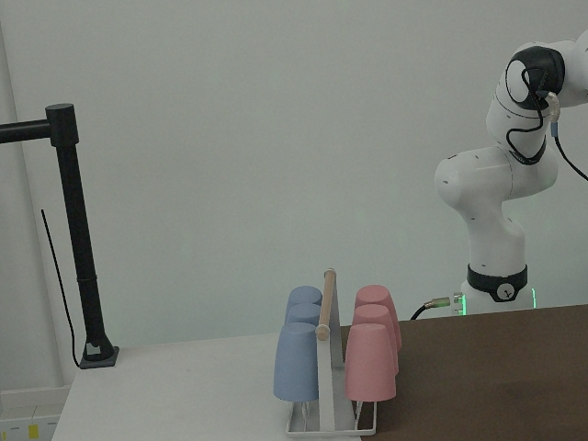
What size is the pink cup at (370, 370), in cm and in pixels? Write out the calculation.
Real size ≈ 11.8 cm
Endpoints: (370, 323), (370, 401)
Apparent size = 401 - 323 = 78 px
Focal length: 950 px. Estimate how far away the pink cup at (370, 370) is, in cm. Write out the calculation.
Distance from the camera = focal length × real size / apparent size = 950 × 11.8 / 78 = 143.7 cm
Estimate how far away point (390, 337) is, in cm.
148.0
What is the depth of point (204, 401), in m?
1.579
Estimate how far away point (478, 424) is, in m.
1.441
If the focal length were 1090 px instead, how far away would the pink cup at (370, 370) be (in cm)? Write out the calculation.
Distance from the camera = focal length × real size / apparent size = 1090 × 11.8 / 78 = 164.9 cm
